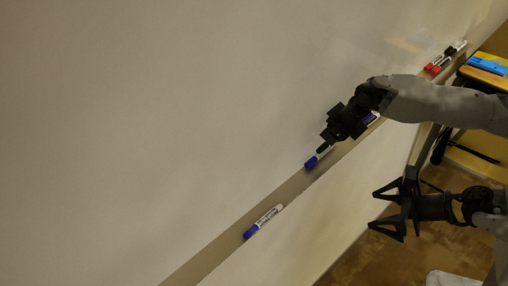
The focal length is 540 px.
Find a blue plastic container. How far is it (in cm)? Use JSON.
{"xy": [495, 71], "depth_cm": 205.1}
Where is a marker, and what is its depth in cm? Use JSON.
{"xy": [260, 222], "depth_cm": 129.9}
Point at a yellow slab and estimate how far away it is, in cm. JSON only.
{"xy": [487, 56], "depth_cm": 213.8}
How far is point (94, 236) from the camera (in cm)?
93.0
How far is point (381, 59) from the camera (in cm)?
157.9
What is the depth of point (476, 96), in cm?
135.3
